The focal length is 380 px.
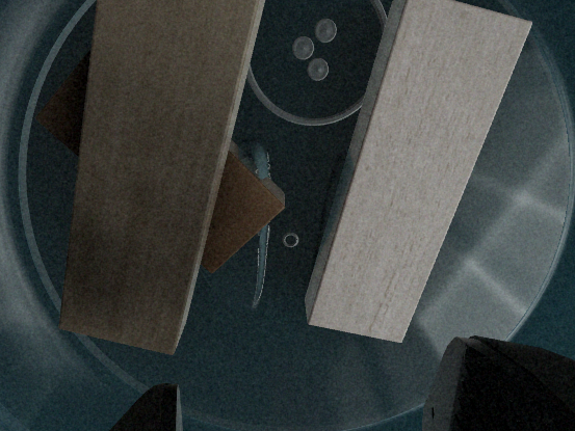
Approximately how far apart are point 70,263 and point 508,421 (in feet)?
0.30

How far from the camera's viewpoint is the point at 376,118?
9.5 cm

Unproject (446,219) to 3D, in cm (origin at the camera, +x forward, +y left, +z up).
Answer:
(10.4, -4.3, -0.1)

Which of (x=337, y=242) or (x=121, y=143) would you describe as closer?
(x=121, y=143)

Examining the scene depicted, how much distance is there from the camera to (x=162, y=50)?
0.07 meters

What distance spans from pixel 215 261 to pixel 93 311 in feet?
0.11

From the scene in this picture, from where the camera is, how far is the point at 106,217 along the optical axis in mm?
86

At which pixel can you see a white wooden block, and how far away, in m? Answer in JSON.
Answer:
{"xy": [450, 86], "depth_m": 0.093}

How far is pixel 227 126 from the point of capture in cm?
8.0

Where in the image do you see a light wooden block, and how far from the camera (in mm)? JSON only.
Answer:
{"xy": [113, 280], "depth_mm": 92}

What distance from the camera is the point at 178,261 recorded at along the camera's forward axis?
9.0cm

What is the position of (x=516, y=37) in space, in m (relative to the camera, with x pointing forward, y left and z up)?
(0.090, -0.052, 0.041)

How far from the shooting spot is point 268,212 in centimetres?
10.2

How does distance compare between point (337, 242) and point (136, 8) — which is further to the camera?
point (337, 242)

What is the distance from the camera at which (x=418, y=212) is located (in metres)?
0.10

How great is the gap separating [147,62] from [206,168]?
24mm

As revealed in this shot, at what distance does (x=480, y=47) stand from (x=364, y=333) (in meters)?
0.08

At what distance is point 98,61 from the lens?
0.248 ft
